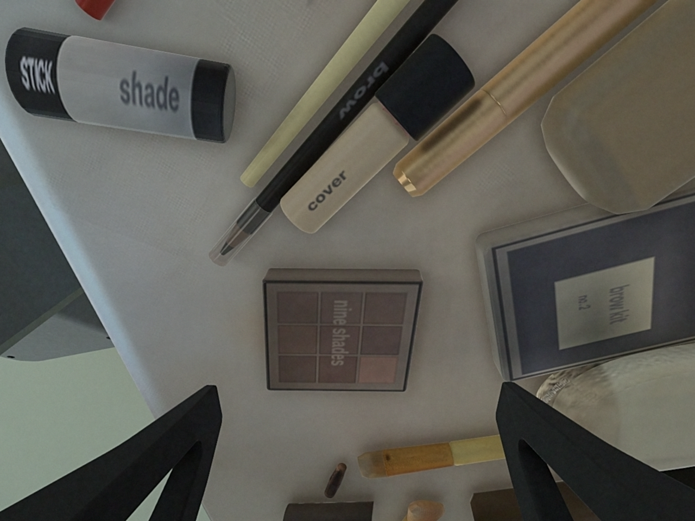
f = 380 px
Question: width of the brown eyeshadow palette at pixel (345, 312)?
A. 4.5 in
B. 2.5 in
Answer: B. 2.5 in

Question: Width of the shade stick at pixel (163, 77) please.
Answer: 0.9 in

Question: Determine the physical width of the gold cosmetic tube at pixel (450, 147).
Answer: 0.6 in

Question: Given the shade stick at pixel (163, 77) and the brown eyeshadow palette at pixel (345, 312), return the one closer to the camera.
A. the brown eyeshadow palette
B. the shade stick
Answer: B. the shade stick

